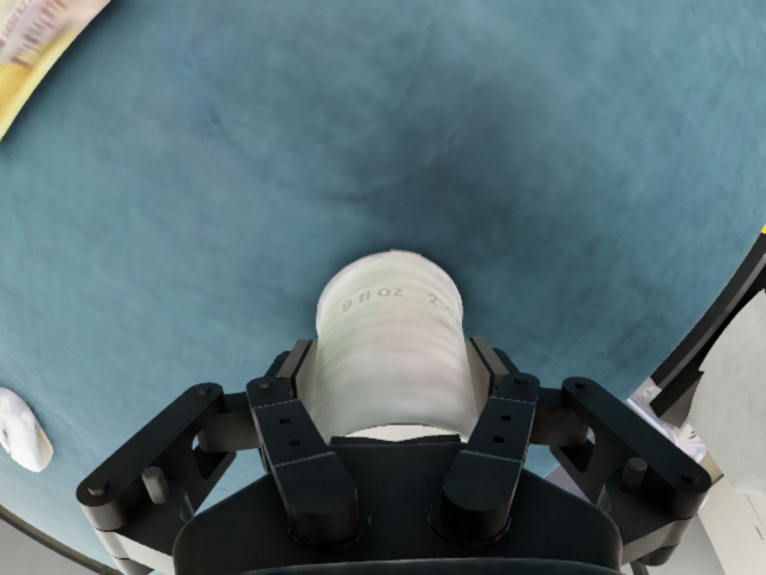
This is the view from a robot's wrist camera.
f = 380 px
### Which way and how far, horizontally and vertically, to line the fingers up with the white computer mouse at x=12, y=435?
Correction is 328 millimetres to the left and 109 millimetres down.

### Project the fingertip-to-white computer mouse at x=12, y=435 vector onto the approach axis: how long is it?
Looks like 26 millimetres.

### Along the approach axis only, how far from the fingertips to the surface at x=464, y=147?
The surface at x=464, y=147: 9 millimetres.

